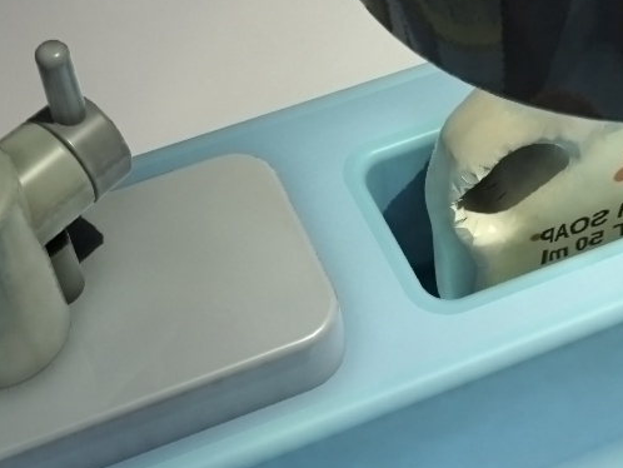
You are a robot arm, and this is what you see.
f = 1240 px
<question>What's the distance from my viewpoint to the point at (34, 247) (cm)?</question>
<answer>20.3 cm</answer>
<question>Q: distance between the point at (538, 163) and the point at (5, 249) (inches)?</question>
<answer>4.3 in</answer>
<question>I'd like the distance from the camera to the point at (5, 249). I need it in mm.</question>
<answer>194 mm</answer>
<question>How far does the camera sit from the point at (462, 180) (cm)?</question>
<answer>24.3 cm</answer>
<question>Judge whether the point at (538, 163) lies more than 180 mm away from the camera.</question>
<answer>yes</answer>
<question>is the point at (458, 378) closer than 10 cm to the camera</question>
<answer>no</answer>
